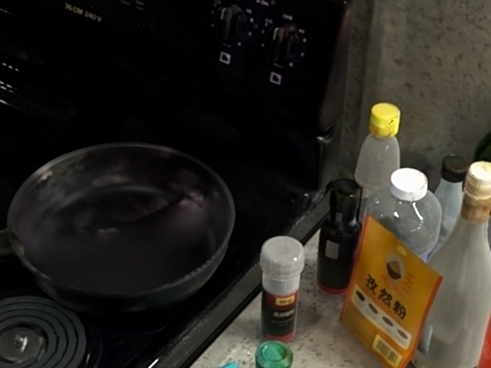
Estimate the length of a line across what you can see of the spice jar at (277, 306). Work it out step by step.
Physical size ≈ 4.2 cm
Opposite edges: (261, 306), (296, 308)
Apparent size = sqrt((296 - 261)^2 + (308 - 306)^2) = 35 px
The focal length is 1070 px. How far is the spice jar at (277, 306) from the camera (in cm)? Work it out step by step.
Distance = focal length * physical size / apparent size = 1070 * 4.2 / 35 = 128.4 cm
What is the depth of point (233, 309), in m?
1.309
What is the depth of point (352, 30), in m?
1.365
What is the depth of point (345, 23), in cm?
125.8
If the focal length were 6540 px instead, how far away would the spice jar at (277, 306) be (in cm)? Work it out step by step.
Distance = focal length * physical size / apparent size = 6540 * 4.2 / 35 = 784.8 cm
